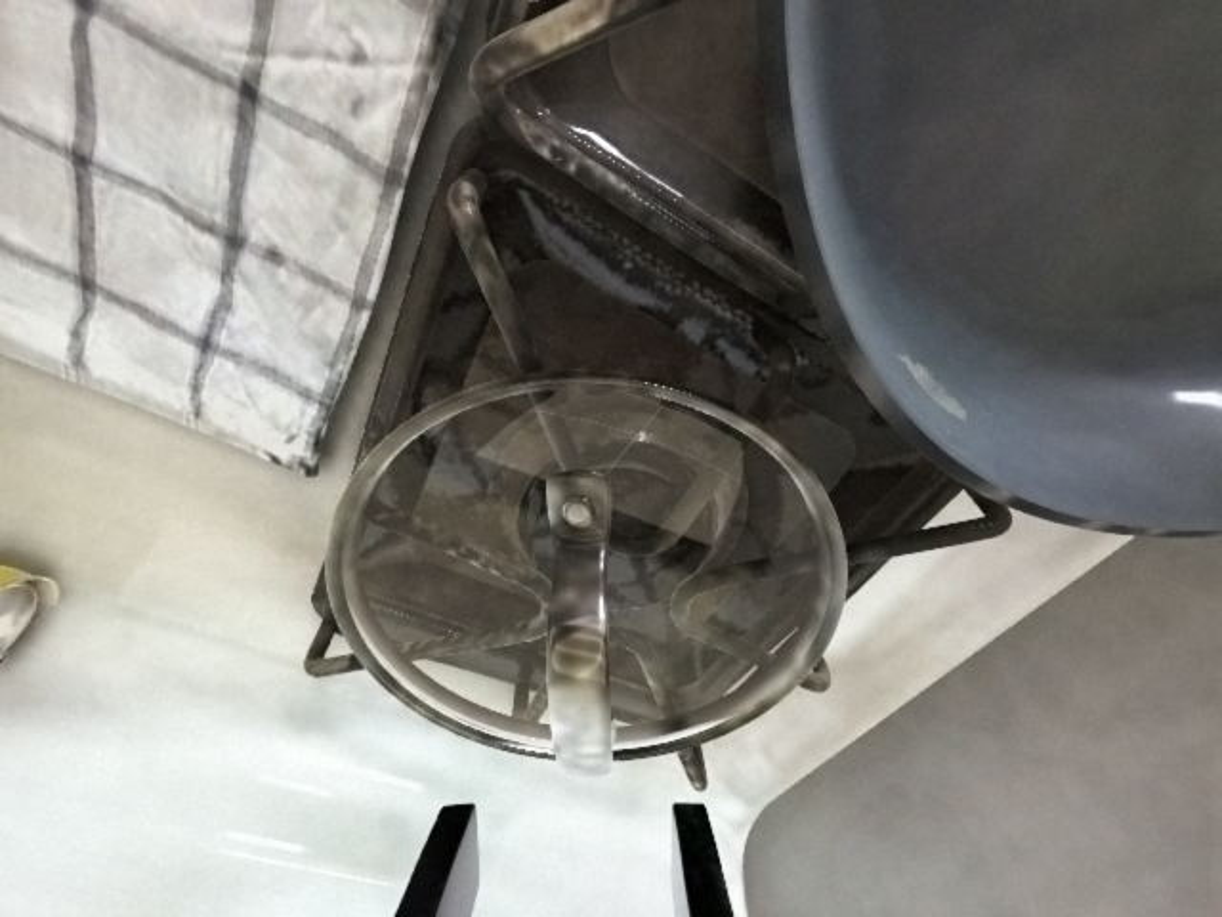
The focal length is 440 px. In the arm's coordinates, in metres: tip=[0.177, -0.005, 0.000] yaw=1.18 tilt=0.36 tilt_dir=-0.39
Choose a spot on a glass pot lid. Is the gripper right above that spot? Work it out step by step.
Glass pot lid: pixel (663, 575)
Spot straight below the gripper: (580, 746)
Offset right in the image: about 0.023 m
Offset up in the image: about 0.028 m
Image right, in the arm's axes = (cos(yaw), sin(yaw)) = (cos(1.18), sin(1.18)) = (0.381, 0.925)
Image up, in the arm's axes = (-sin(yaw), cos(yaw)) = (-0.925, 0.381)
Move = offset right * image right + offset up * image up = 0.023 * (0.381, 0.925) + 0.028 * (-0.925, 0.381) = (-0.017, 0.032) m
New position = tip + move = (0.177, -0.005) + (-0.017, 0.032) = (0.160, 0.027) m
Length of the move = sqrt((-0.017)^2 + 0.032^2) = 0.036 m
Lined up (within 0.02 m)? 0.036 >= 0.02, so no
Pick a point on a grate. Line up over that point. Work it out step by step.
Grate: pixel (508, 35)
Spot straight below the gripper: (580, 746)
Offset right in the image: about -0.013 m
Offset up in the image: about 0.153 m
Image right, in the arm's axes = (cos(yaw), sin(yaw)) = (cos(1.18), sin(1.18)) = (0.381, 0.925)
Image up, in the arm's axes = (-sin(yaw), cos(yaw)) = (-0.925, 0.381)
Move = offset right * image right + offset up * image up = -0.013 * (0.381, 0.925) + 0.153 * (-0.925, 0.381) = (-0.146, 0.046) m
New position = tip + move = (0.177, -0.005) + (-0.146, 0.046) = (0.031, 0.041) m
Length of the move = sqrt((-0.146)^2 + 0.046^2) = 0.153 m
Lined up to begin with (within 0.02 m)? 0.153 >= 0.02, so no
